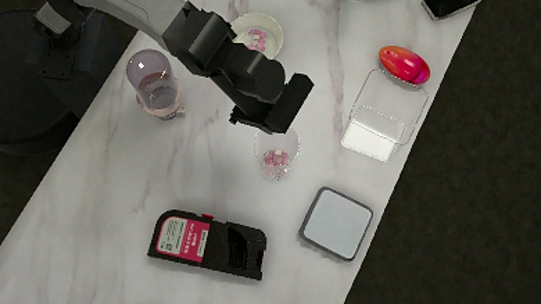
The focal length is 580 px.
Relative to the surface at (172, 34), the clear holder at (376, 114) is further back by 0.43 meters.
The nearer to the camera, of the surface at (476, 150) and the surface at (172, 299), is the surface at (172, 299).
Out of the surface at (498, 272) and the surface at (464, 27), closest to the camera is the surface at (464, 27).
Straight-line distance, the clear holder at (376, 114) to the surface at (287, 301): 0.43 meters.
